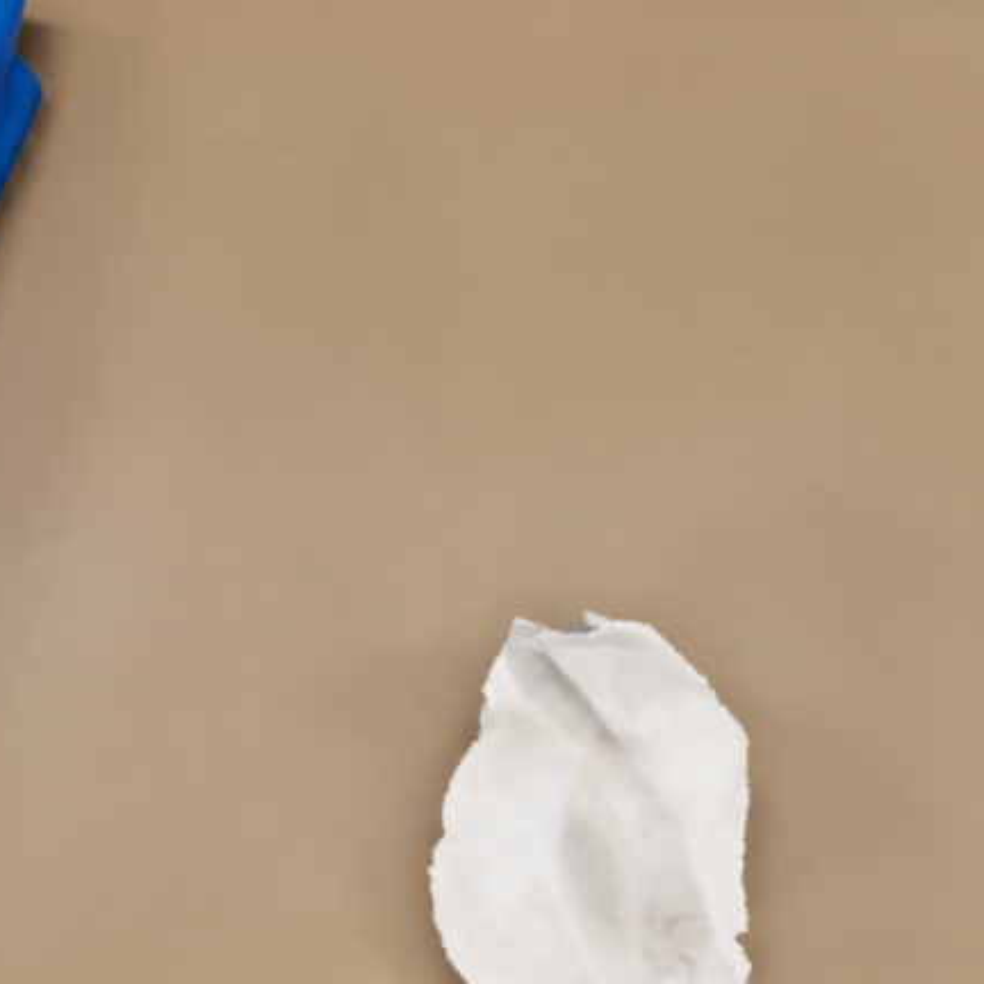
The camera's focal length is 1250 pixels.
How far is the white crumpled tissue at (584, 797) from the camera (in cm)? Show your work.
Actual span: about 6.3 cm
Edges: (444, 797), (749, 797)
Span in pixels = 749 - 444 = 305 px
Depth = focal length * actual span / span in pixels = 1250 * 6.3 / 305 = 25.8 cm
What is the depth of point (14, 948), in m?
0.261
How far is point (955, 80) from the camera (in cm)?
34.5
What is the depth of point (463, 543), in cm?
29.5
